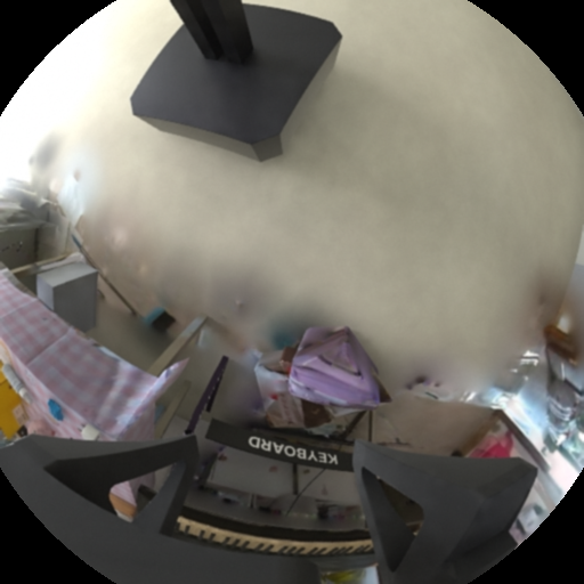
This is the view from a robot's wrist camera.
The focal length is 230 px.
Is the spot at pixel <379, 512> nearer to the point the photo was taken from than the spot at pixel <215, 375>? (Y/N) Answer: Y.
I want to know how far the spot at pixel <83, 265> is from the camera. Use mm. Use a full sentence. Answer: Relative to the camera, the spot at pixel <83, 265> sits at a depth of 894 mm.
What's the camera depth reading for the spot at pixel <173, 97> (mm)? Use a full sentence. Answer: The spot at pixel <173, 97> has a depth from the camera of 507 mm.
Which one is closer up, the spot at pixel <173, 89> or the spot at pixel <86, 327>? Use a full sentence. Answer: In the comparison between the spot at pixel <173, 89> and the spot at pixel <86, 327>, the closer to the camera is the spot at pixel <173, 89>.
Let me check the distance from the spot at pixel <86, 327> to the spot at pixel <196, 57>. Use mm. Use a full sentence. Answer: Going straight from the spot at pixel <86, 327> to the spot at pixel <196, 57> covers 1361 mm.
